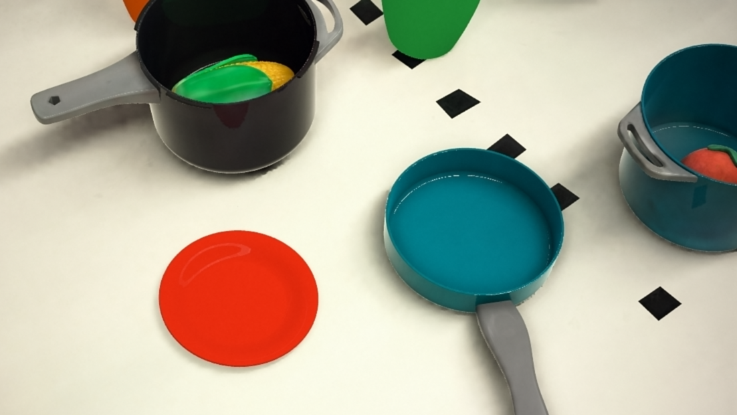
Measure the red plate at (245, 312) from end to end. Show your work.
True size ≈ 9.8 cm
Endpoints: (158, 298), (318, 298)
Size in pixels = 318 − 158 = 160 px
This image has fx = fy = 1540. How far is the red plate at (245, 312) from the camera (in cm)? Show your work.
Distance from the camera = focal length × true size ÷ size in pixels = 1540 × 9.8 ÷ 160 = 94.3 cm
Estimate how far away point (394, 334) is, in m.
0.950
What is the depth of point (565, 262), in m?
0.988
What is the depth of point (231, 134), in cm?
95.7
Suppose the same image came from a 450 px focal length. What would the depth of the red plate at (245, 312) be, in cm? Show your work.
Distance from the camera = focal length × true size ÷ size in pixels = 450 × 9.8 ÷ 160 = 27.6 cm
